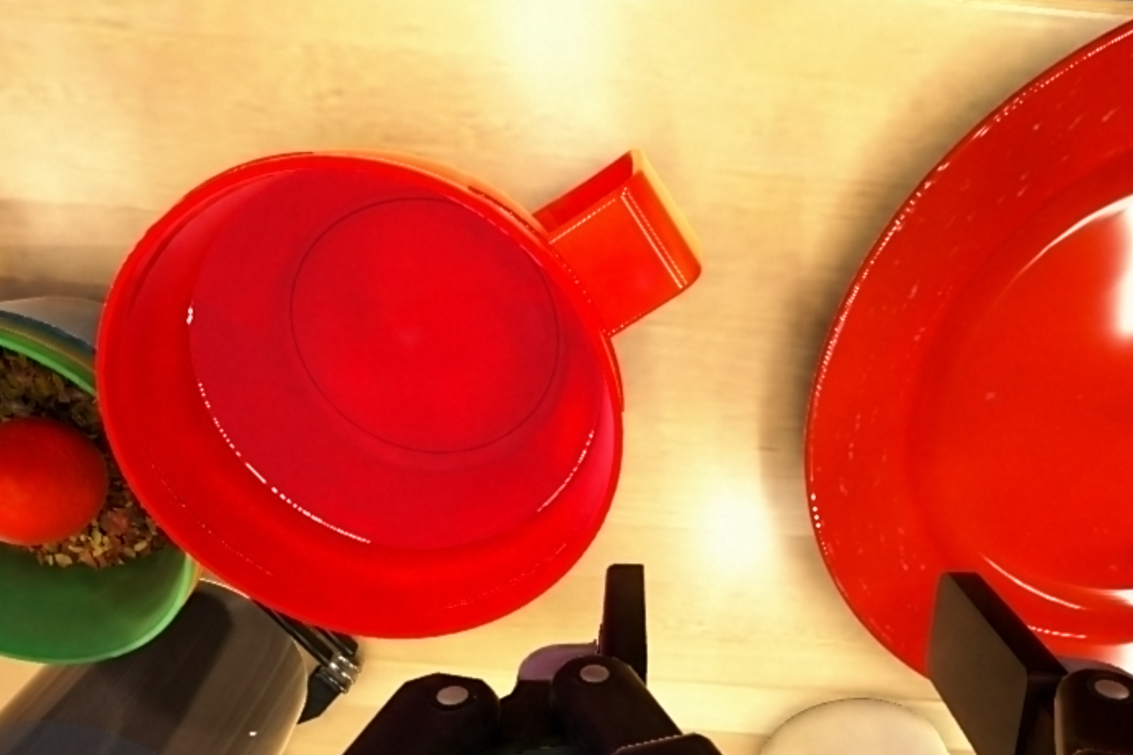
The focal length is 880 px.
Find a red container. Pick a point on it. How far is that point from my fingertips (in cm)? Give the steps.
Where the fingertips would meet: pixel (784, 603), depth ≈ 16.7 cm
Red container: pixel (342, 438), depth ≈ 27.7 cm
Ahead = object depth - fingertip depth = 27.7 - 16.7 = 11.0 cm
Right of the fingertips ≈ -11.7 cm
Down from the fingertips ≈ -3.8 cm
Straight-line distance = sqrt(ahead^2 + right^2 + down^2) = sqrt(11.0^2 + (-11.7)^2 + (-3.8)^2) = 16.5 cm
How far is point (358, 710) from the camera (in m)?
0.390
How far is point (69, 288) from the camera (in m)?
0.299
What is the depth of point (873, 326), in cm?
27.1
